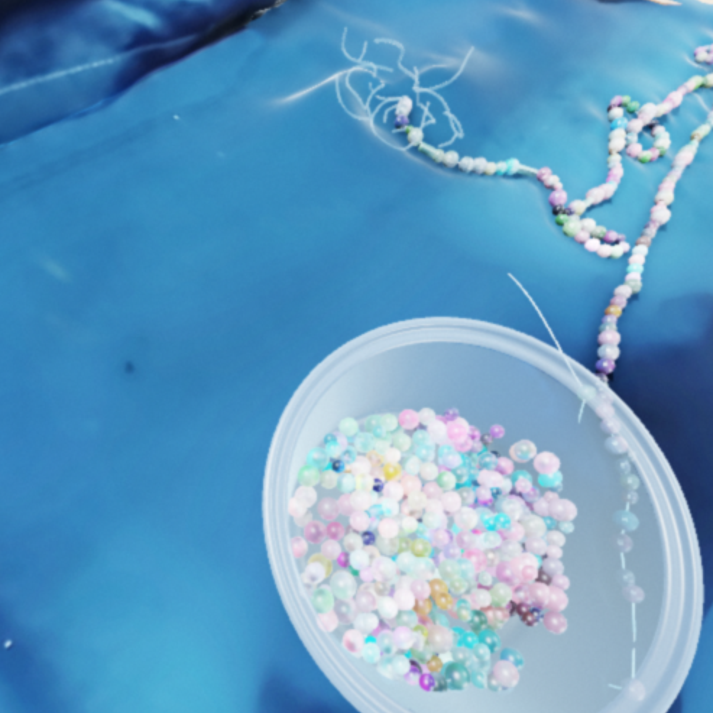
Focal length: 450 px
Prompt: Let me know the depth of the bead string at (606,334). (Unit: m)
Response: 0.278

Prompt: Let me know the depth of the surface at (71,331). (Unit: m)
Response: 0.210

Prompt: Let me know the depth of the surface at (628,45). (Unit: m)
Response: 0.463

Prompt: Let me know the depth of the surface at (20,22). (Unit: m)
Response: 0.252

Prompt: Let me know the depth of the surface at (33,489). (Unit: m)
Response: 0.167

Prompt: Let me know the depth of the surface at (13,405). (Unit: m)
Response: 0.183

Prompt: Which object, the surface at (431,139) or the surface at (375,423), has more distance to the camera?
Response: surface at (431,139)

